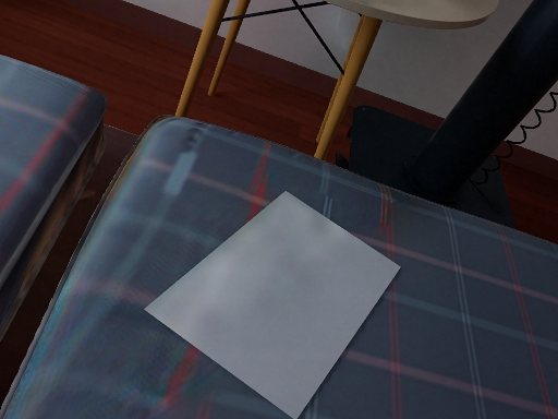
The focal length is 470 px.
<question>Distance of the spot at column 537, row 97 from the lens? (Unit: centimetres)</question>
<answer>108.3</answer>
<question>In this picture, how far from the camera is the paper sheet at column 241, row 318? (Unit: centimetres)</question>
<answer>56.4</answer>
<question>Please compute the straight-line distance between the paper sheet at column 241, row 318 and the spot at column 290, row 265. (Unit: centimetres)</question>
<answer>11.0</answer>
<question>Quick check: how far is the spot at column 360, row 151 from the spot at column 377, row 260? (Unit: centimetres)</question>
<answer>72.1</answer>
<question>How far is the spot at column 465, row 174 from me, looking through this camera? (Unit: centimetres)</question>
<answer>126.6</answer>
